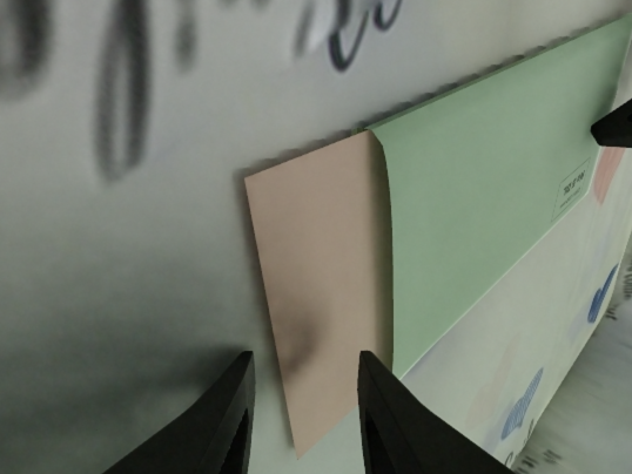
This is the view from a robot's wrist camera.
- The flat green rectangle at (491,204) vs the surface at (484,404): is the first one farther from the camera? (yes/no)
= No.
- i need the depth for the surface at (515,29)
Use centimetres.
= 15.5
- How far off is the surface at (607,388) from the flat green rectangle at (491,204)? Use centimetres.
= 49.6
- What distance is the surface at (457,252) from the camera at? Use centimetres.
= 16.3
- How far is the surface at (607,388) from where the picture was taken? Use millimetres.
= 514
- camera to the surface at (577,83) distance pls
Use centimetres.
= 19.2
